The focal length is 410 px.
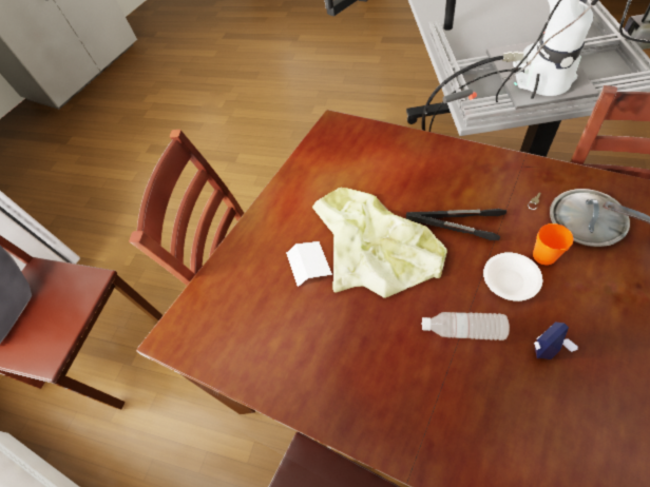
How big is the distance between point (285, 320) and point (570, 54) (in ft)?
3.705

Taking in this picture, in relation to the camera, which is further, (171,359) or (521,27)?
(521,27)

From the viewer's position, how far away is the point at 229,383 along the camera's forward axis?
1007mm

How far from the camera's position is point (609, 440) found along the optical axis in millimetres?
830

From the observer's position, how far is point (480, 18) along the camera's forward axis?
1.723 m

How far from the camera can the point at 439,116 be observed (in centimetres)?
254.2

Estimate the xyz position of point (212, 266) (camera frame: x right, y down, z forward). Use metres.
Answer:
(-0.331, 0.068, 1.212)

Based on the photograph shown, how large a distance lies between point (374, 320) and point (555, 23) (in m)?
0.985

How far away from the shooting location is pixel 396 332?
102.1cm

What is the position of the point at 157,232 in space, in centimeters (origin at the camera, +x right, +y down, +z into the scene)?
(-45.7, -2.9, 112.9)

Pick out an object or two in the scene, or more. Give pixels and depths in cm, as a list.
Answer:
- clear plastic water bottle [464, 325]: 94.8 cm
- white round dish [517, 285]: 104.4 cm
- yellow-green cloth [362, 233]: 117.9 cm
- chair [155, 208]: 115.2 cm
- white paper [300, 260]: 115.2 cm

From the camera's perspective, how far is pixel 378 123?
57.34 inches

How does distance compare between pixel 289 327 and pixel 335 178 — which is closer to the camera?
pixel 289 327

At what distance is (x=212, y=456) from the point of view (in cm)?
162.4

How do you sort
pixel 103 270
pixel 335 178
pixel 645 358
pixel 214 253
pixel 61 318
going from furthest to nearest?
pixel 103 270 → pixel 61 318 → pixel 335 178 → pixel 214 253 → pixel 645 358

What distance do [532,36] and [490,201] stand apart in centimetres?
84.9

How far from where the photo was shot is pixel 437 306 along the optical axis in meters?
1.046

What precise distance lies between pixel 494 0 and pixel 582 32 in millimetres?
747
